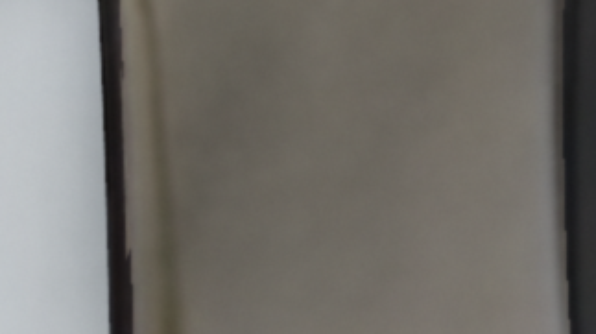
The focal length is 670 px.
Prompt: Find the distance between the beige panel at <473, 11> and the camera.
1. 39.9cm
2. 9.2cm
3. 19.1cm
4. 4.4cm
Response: 3.

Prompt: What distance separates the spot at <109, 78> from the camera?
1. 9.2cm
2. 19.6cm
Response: 2.

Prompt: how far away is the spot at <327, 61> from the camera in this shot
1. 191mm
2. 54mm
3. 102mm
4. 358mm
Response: 1.

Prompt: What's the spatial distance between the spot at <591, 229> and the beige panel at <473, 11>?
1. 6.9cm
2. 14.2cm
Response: 1.

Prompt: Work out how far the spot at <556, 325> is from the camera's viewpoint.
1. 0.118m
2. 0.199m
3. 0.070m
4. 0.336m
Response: 2.

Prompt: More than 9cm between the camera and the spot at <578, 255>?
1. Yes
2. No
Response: 1.

